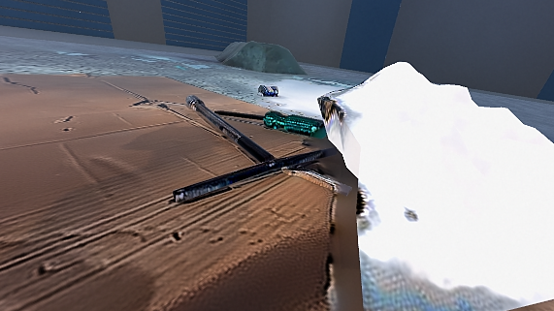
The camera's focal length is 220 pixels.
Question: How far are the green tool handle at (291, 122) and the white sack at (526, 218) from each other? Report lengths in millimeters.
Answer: 272

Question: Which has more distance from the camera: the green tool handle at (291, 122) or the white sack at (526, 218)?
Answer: green tool handle

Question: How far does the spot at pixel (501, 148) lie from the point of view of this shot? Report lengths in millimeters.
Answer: 151

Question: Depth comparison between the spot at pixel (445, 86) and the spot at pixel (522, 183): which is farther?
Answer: spot at pixel (445, 86)

